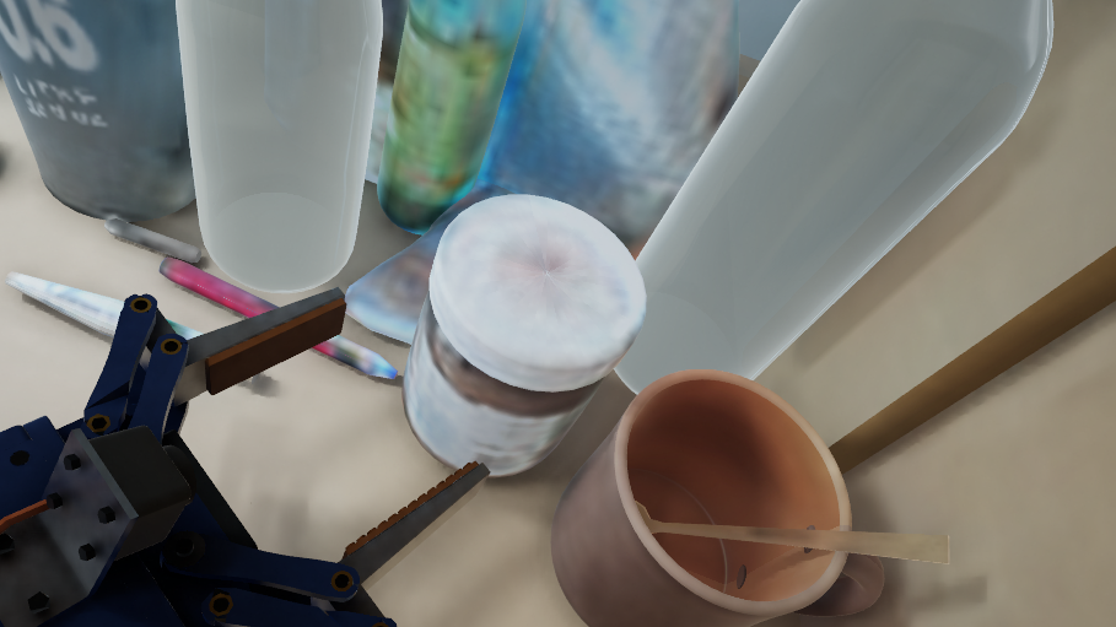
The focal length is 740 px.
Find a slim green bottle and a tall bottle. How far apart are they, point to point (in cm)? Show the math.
Slim green bottle: pixel (446, 96), depth: about 33.1 cm
Tall bottle: pixel (282, 158), depth: about 28.8 cm
Offset across the image: about 7.0 cm
Depth offset = 33.1 - 28.8 = 4.3 cm
Total distance = sqrt(offset across the image^2 + depth offset^2) = sqrt(7.0^2 + 4.3^2) = 8.2 cm
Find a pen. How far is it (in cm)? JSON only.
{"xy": [172, 271], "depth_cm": 34.3}
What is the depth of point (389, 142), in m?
0.370
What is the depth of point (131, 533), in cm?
17.7
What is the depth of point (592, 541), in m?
0.282
